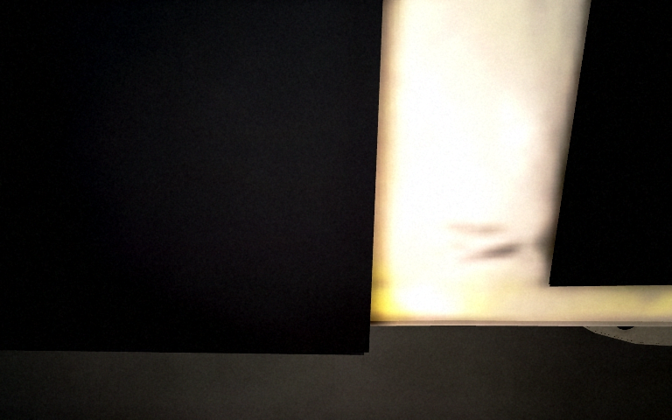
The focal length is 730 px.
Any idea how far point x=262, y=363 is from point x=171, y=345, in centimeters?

About 117 centimeters, straight-line.

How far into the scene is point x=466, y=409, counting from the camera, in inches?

About 60 inches from the camera.

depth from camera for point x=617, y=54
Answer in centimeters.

Close to 24 centimeters.

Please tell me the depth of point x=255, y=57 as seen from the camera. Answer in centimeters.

It's roughly 24 centimeters from the lens.

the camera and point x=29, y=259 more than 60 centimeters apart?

no

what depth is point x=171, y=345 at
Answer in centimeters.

I'd say 32 centimeters.

